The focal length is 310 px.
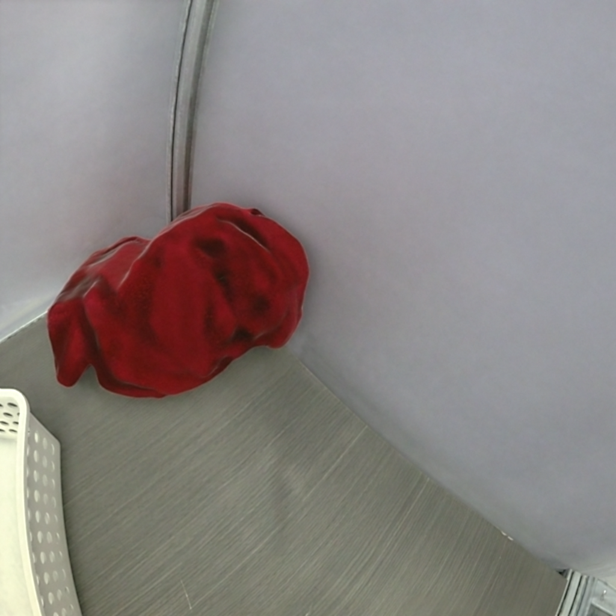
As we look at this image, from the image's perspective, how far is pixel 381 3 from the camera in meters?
0.12

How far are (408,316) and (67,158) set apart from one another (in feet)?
1.15

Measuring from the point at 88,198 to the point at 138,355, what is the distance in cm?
21.6

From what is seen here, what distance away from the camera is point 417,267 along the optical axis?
197 mm

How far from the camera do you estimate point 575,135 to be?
0.10 m

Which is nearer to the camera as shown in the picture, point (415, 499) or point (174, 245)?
point (174, 245)

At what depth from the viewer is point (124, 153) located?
273mm

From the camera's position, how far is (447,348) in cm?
20.5

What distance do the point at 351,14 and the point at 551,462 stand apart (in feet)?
1.19

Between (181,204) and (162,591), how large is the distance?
40.9 centimetres

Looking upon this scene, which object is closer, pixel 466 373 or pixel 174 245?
pixel 466 373

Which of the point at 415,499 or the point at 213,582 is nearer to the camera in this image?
the point at 213,582

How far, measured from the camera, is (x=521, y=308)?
16.0 cm

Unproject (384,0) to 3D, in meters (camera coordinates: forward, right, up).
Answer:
(0.120, 0.047, 0.190)

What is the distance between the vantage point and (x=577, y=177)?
0.356 feet

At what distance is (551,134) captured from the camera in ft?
0.35

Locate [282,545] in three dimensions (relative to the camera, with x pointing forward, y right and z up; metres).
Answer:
(0.200, -0.021, -0.194)

